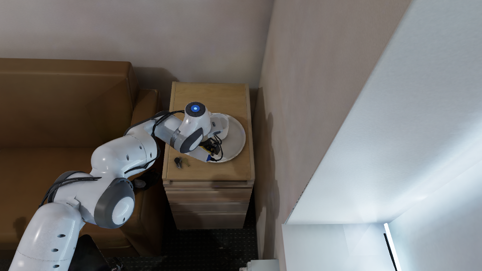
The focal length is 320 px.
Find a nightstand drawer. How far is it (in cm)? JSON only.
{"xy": [245, 195], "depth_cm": 147.2}
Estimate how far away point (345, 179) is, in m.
0.901
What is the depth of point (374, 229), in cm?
123.3
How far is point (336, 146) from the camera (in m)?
0.747
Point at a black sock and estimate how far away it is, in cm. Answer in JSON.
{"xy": [141, 182], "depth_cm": 129.5}
